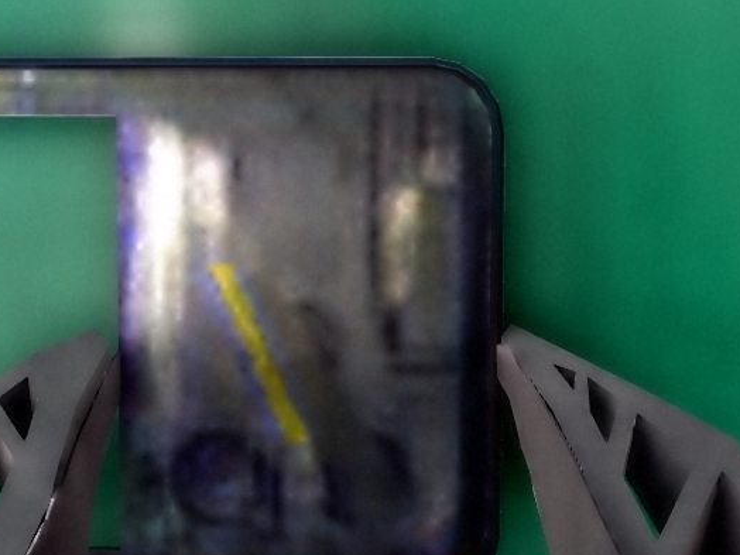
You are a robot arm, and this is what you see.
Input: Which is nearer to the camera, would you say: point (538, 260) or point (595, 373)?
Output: point (595, 373)
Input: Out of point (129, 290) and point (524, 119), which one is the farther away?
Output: point (524, 119)
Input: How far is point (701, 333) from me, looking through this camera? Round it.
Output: around 21 centimetres
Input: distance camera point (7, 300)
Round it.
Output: around 20 centimetres
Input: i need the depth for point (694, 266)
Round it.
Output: around 21 centimetres
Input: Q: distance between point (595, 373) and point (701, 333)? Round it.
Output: around 5 centimetres
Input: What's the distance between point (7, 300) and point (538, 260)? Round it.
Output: around 9 centimetres
